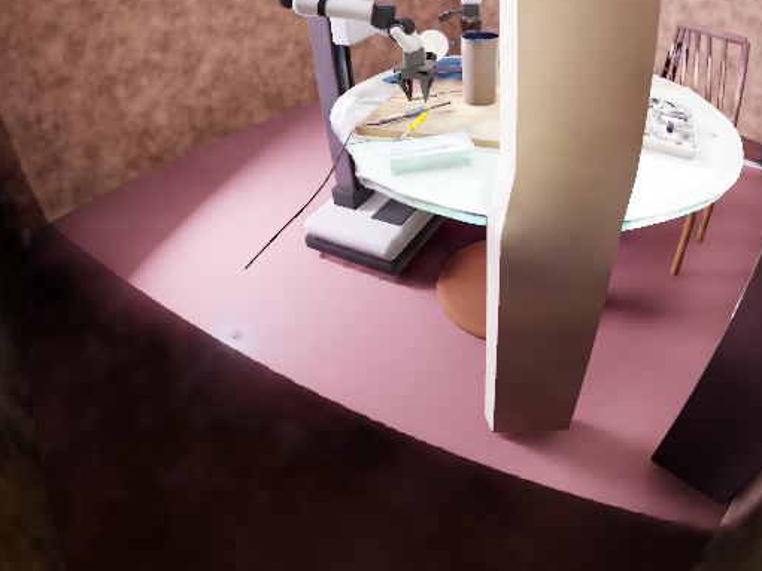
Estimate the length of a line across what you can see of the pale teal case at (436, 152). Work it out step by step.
Physical size ≈ 19.7 cm
Endpoints: (389, 158), (474, 148)
Size in pixels = √((474 − 389)² + (158 − 148)²) = 86 px
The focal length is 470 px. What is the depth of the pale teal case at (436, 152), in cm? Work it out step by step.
Depth = focal length × physical size ÷ size in pixels = 470 × 19.7 ÷ 86 = 107.7 cm
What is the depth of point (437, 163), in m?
1.07
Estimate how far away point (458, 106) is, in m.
1.34
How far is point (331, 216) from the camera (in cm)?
195.0
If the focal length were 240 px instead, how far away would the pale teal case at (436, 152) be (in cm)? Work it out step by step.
Depth = focal length × physical size ÷ size in pixels = 240 × 19.7 ÷ 86 = 55.0 cm
